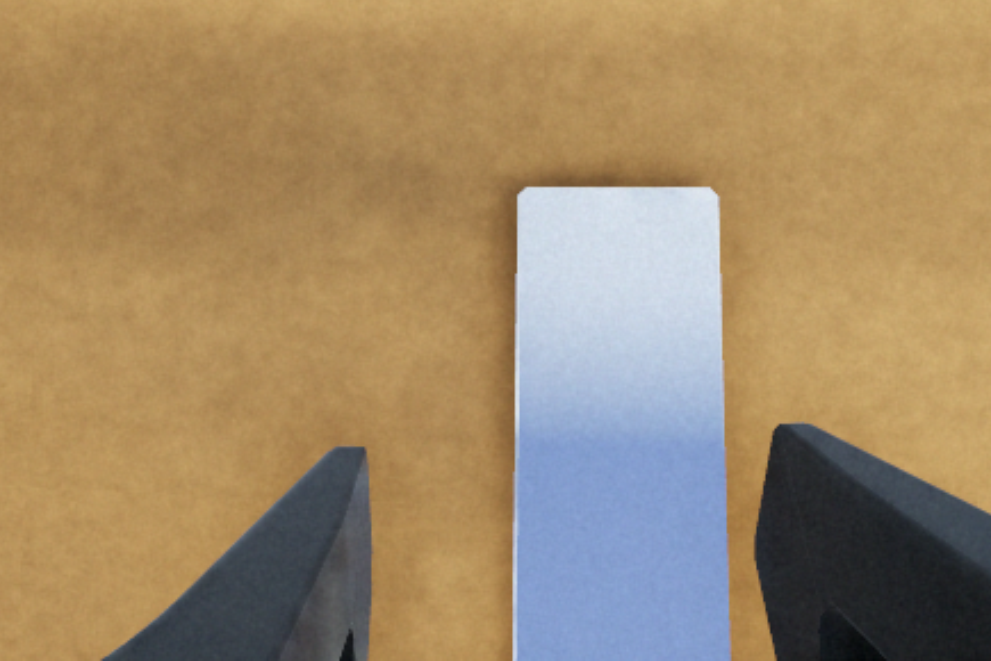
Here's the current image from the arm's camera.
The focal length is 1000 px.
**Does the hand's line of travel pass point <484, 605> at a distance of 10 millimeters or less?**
no

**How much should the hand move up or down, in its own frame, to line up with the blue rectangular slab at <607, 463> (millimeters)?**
You'd move 12 millimeters down.

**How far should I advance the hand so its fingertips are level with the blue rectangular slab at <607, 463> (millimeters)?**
It's 19 millimeters.

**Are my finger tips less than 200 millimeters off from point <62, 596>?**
yes

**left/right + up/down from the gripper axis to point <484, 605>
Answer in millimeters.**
You'd move 6 millimeters left and 26 millimeters down.

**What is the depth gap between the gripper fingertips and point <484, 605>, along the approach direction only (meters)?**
About 0.014 meters, forward only.

